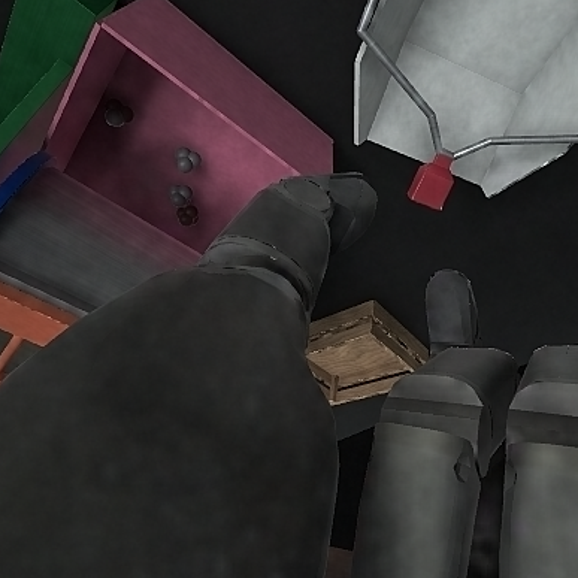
which is deeper the rotating drum @ 0,197 or the surface at 544,421
the rotating drum @ 0,197
which is deeper the surface at 251,154 or the surface at 333,300
the surface at 333,300
which is deeper the surface at 121,469 or the surface at 226,308
the surface at 226,308
which is deeper the surface at 63,82 or the surface at 532,21
the surface at 63,82
Not the pixel distance, the real one: how far is the rotating drum @ 0,197 from the surface at 226,308?
approximately 14.7 cm
Roughly how far is the surface at 544,421 from the surface at 63,82 in the actual scene?
approximately 25.9 cm
